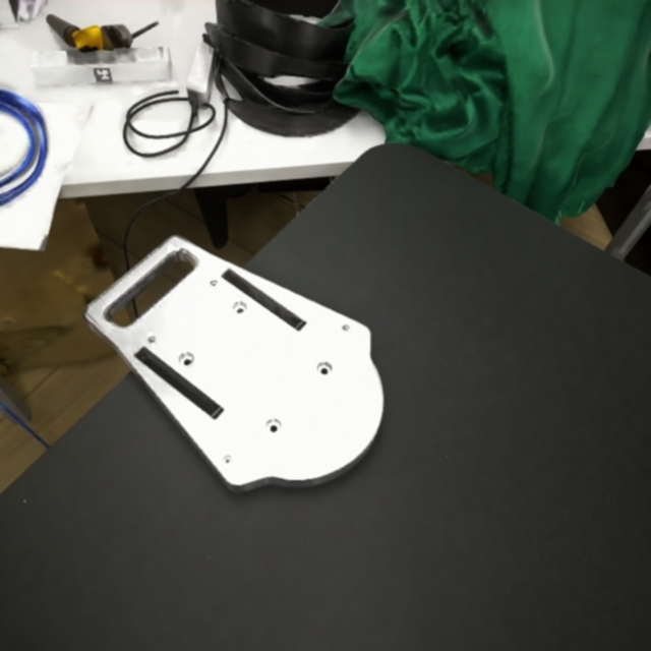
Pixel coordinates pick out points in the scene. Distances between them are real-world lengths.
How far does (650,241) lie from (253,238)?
38.59 inches

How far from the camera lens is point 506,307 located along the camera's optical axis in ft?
2.064

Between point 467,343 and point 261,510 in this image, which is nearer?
point 261,510

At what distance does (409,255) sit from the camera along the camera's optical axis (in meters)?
0.655

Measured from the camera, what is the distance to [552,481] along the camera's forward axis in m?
0.539

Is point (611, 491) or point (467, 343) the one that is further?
point (467, 343)

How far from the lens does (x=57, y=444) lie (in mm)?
530

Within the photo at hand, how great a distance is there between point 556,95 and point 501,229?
0.185m

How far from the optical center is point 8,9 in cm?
82.1

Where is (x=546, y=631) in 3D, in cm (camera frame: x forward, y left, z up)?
(47.8, -16.8, -23.2)

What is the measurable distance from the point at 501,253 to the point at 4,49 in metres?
0.686

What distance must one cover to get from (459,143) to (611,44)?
0.662 ft

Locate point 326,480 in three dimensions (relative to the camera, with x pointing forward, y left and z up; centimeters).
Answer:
(52.2, 0.0, -12.9)

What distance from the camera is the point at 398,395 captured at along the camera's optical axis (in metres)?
0.572

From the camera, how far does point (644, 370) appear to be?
601 millimetres

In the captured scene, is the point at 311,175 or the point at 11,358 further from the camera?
the point at 11,358

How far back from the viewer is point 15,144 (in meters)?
0.733
